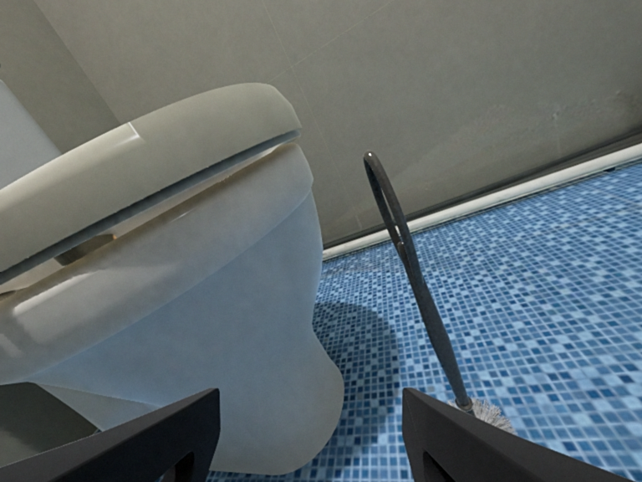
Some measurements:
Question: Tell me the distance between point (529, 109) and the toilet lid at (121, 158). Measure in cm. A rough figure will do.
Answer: 98

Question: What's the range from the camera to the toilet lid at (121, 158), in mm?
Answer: 140

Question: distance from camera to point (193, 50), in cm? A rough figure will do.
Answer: 82

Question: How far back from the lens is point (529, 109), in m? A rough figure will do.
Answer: 0.73

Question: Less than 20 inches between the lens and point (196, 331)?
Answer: Yes

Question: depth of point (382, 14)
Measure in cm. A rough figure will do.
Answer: 69

